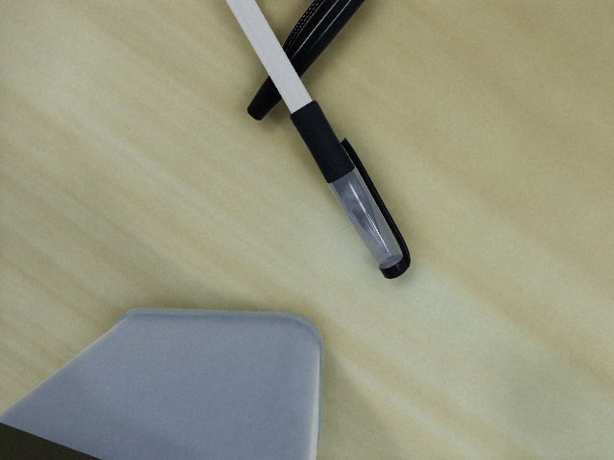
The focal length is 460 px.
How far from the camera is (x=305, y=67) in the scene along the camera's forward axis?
0.500 ft

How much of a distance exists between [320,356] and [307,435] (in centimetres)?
5.9

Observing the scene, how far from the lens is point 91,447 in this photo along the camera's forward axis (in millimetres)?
95

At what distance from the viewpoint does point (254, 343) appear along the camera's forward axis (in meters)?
0.148

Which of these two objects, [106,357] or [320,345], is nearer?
[106,357]

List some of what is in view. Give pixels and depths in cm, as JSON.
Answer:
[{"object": "white pen", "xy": [338, 163], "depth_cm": 14.9}]

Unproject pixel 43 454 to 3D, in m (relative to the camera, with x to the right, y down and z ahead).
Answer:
(-0.041, 0.035, 0.072)

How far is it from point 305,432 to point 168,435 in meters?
0.033

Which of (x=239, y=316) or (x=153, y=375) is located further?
(x=239, y=316)

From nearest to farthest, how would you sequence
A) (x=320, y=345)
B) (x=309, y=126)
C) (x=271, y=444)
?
(x=271, y=444)
(x=309, y=126)
(x=320, y=345)

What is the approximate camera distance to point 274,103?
15.5 centimetres

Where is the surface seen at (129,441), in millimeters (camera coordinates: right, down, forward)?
(-38, 45, 97)

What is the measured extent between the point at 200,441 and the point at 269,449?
15 millimetres

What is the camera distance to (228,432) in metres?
0.101

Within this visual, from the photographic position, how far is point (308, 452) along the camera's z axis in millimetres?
110

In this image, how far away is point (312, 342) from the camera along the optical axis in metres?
0.163

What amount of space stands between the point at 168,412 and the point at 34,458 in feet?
0.130

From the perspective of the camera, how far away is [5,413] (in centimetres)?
10.8
